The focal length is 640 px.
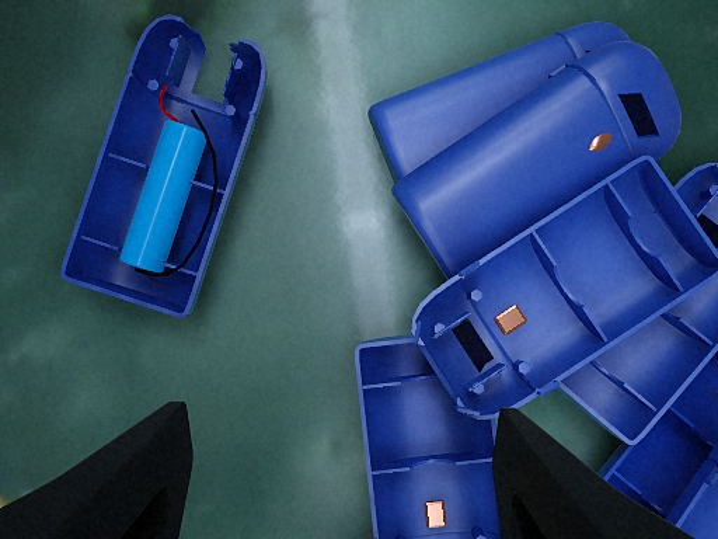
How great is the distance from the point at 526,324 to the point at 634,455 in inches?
2.48

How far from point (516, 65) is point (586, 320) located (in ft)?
0.282

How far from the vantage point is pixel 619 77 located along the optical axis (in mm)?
193

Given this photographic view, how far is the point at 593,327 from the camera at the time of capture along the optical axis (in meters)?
0.196

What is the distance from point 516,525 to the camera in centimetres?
10.2

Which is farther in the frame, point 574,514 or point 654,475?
point 654,475

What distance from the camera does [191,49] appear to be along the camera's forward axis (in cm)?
21.9

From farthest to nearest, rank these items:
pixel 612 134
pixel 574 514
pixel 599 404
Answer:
pixel 599 404 > pixel 612 134 > pixel 574 514

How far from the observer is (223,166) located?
0.219 m

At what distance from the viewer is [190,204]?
0.725 feet

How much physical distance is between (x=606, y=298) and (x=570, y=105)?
0.062 metres

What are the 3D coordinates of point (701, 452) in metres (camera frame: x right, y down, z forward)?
(0.118, 0.063, 0.221)

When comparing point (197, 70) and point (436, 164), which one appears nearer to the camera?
point (436, 164)

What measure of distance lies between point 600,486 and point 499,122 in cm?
14.0

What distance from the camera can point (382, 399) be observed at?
0.219 meters

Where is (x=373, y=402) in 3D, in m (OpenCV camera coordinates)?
(0.005, 0.045, 0.217)

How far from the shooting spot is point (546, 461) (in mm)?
88
